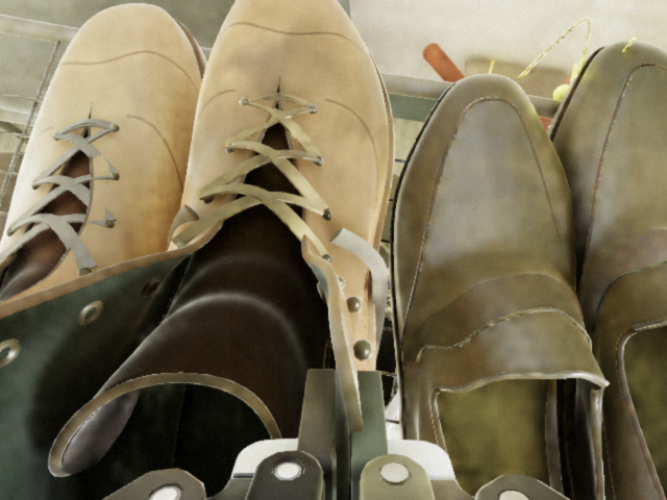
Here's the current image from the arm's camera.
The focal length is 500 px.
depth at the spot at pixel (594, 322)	10 inches.
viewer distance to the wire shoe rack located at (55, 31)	14 inches.
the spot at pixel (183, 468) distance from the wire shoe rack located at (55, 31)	13 inches.
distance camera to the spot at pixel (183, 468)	9 inches.
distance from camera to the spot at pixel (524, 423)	11 inches.
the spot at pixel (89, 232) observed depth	8 inches.
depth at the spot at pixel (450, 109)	11 inches.
